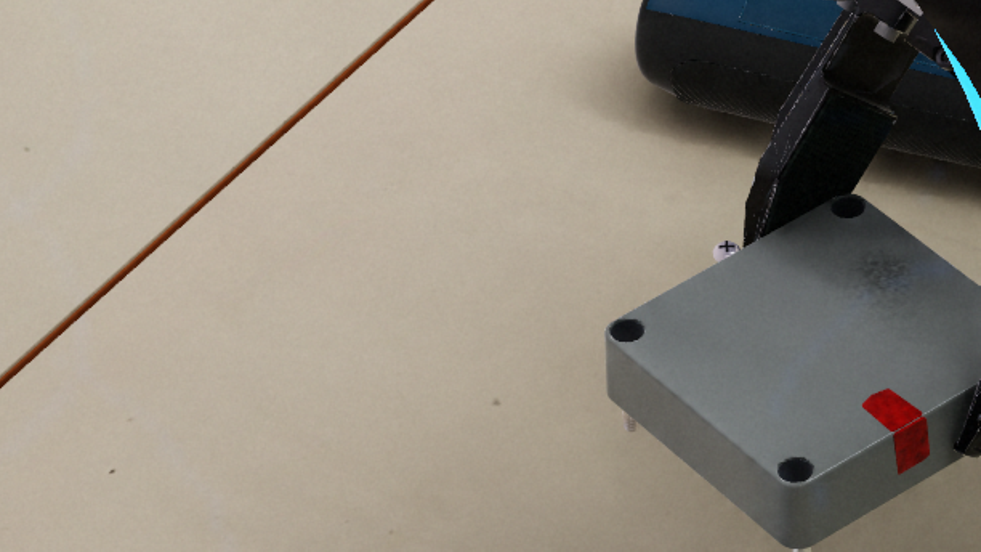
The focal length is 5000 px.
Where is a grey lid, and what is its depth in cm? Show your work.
Position in the image: (802, 408)
Opposite edges: (675, 455), (972, 280)
Span in pixels = sqrt((972 - 675)**2 + (455 - 280)**2) = 345 px
Real span ~ 8.3 cm
Depth = focal length * real span / span in pixels = 5000 * 8.3 / 345 = 120.3 cm
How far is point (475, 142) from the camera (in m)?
1.396
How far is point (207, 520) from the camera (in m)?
1.290
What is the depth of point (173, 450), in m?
1.312
